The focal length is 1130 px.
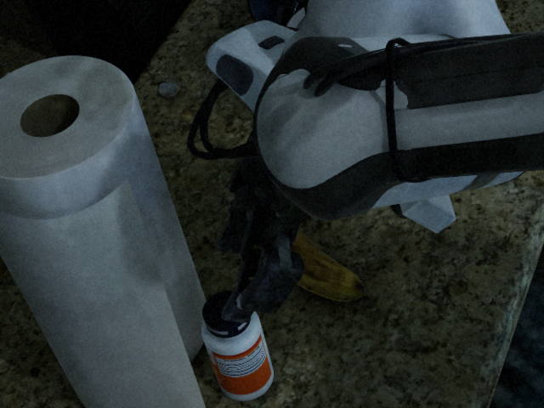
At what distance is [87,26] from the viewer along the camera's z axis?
1.417 metres

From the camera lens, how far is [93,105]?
2.801 ft

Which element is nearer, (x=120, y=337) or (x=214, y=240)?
(x=120, y=337)

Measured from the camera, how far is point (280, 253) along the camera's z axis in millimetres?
790

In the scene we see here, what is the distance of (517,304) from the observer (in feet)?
3.355

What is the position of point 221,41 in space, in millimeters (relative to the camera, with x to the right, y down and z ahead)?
(-35, -111, 770)

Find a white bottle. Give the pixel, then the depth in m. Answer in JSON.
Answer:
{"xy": [243, 345], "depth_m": 0.930}

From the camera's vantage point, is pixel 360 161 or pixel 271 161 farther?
pixel 271 161

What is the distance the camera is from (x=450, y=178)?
0.630 metres

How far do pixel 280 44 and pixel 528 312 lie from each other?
75.6 centimetres

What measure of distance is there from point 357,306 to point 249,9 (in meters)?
0.386

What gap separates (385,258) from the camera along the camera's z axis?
107.1 centimetres

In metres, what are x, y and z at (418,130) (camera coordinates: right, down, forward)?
(0.071, -0.036, 0.545)

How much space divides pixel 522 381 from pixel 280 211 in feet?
2.198

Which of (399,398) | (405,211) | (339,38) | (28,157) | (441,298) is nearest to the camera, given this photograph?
(339,38)

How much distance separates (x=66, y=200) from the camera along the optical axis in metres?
0.831

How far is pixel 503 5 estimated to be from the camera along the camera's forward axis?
128.6 cm

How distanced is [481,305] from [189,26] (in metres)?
0.533
